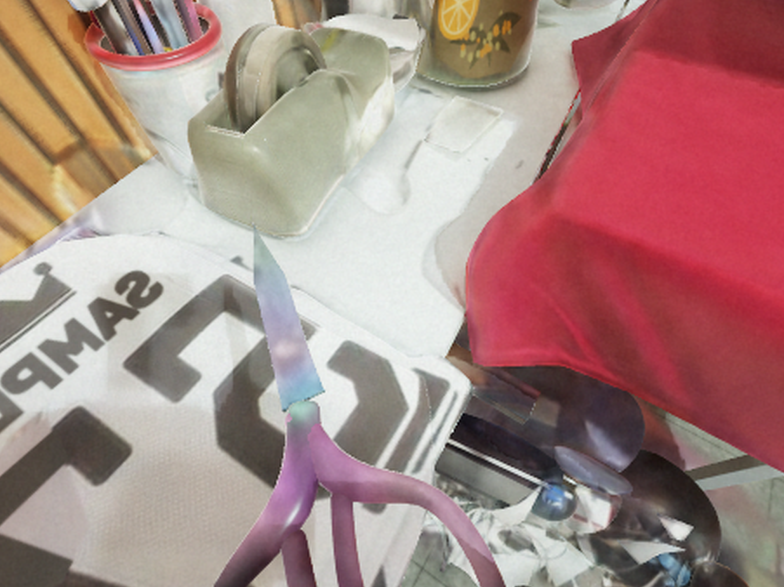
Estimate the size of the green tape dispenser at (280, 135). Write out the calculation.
Actual size: about 19.1 cm
Edges: (230, 218), (345, 29)
Apparent size = sqrt((345 - 230)^2 + (218 - 29)^2) = 221 px
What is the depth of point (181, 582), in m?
0.170
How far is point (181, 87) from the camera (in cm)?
26.7
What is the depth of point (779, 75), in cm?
25.1
